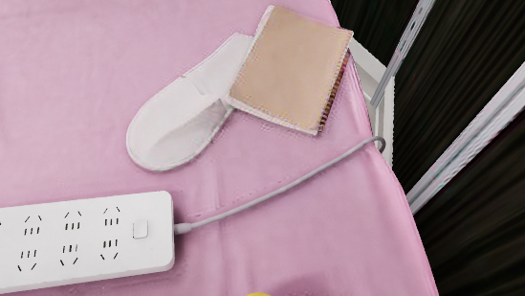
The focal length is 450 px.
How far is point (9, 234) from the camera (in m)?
0.50
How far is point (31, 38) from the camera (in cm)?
68.8
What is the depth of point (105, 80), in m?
0.66
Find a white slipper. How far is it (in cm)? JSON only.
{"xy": [157, 141], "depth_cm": 59.5}
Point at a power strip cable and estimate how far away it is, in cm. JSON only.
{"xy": [200, 224], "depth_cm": 54.4}
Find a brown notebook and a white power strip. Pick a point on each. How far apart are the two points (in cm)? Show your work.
Brown notebook: pixel (282, 88), depth ≈ 67.8 cm
White power strip: pixel (54, 253), depth ≈ 49.4 cm
Gap in the image plane ≈ 31.4 cm
Depth gap = 67.8 - 49.4 = 18.4 cm
Distance = √(gap in the image plane² + depth gap²) = √(31.4² + 18.4²) = 36.4 cm
